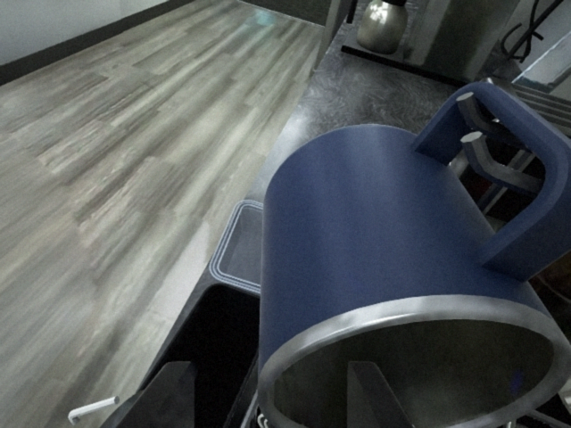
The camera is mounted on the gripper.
The depth of the surface at (349, 88) is 101.6 cm.
The camera's distance to the coffee pot @ (387, 37) comes out to 119.1 cm.
Going straight from the coffee pot @ (387, 37) to the surface at (414, 304) covers 130.0 cm.
Comparing the surface at (451, 355) and the surface at (507, 268), the smaller distance from the camera belongs to the surface at (507, 268).
